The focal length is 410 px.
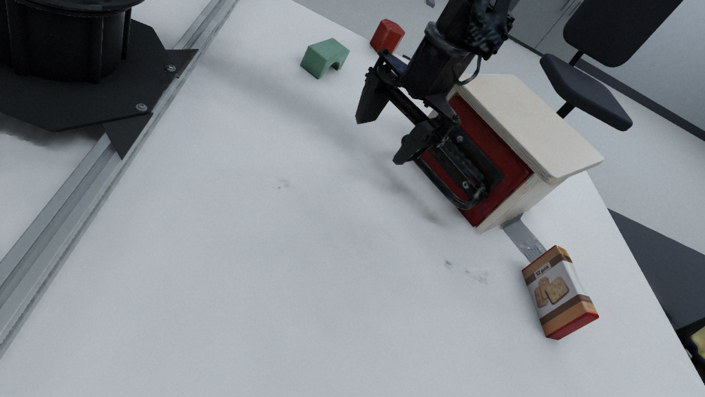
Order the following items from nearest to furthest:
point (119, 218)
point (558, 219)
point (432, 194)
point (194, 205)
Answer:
1. point (119, 218)
2. point (194, 205)
3. point (432, 194)
4. point (558, 219)

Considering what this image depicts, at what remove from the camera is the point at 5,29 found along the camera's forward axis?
264 mm

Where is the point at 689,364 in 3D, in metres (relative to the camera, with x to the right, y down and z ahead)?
(0.384, 0.188, 0.462)

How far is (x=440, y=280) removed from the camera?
371 millimetres

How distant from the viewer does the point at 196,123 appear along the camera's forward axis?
14.29 inches

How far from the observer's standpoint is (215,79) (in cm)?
41.5

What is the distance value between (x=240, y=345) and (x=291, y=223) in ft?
0.363

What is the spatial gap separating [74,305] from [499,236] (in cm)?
39.7

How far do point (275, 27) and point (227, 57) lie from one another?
124 millimetres

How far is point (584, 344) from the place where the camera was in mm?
403

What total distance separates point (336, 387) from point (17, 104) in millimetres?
278

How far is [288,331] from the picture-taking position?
0.899 ft

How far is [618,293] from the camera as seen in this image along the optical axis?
492 mm

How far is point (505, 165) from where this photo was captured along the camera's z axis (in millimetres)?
406

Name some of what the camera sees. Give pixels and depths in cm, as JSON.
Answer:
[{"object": "red hexagonal block", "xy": [387, 37], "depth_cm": 61.9}, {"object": "wooden drawer box", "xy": [512, 123], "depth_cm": 41.0}, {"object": "green block", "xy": [312, 57], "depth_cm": 49.2}]

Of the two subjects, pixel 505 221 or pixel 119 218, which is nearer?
pixel 119 218

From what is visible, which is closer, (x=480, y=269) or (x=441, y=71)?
(x=441, y=71)

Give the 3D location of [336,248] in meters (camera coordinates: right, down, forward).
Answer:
(-0.014, 0.042, 0.340)
